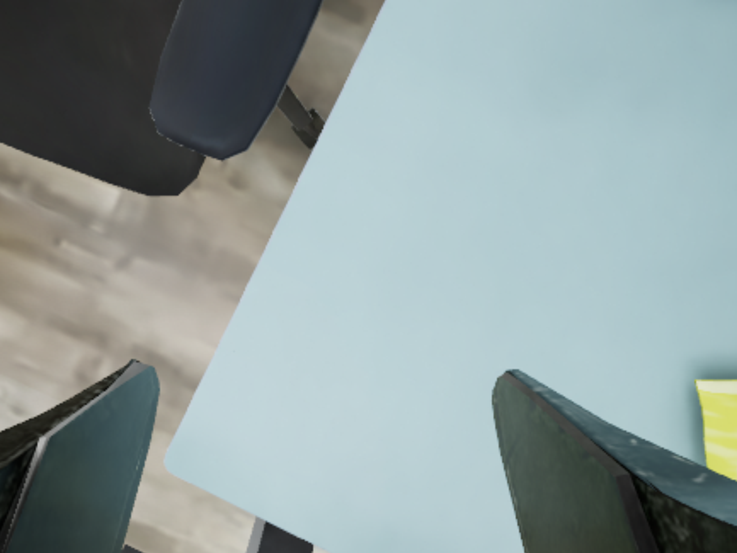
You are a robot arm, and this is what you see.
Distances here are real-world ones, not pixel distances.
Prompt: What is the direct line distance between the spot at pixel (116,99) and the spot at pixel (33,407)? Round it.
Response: Roughly 82 cm.

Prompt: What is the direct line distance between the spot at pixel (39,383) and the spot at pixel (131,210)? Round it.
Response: Roughly 40 cm.

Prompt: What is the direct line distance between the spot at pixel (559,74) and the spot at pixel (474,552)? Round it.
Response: Roughly 26 cm.

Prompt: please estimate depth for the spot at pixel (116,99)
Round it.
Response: Roughly 58 cm.

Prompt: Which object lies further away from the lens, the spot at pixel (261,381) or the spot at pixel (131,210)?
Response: The spot at pixel (131,210).

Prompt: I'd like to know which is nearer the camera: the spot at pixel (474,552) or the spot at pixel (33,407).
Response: The spot at pixel (474,552).

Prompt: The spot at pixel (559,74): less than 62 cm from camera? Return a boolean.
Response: True

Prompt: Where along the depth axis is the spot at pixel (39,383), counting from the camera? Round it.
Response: Roughly 114 cm.

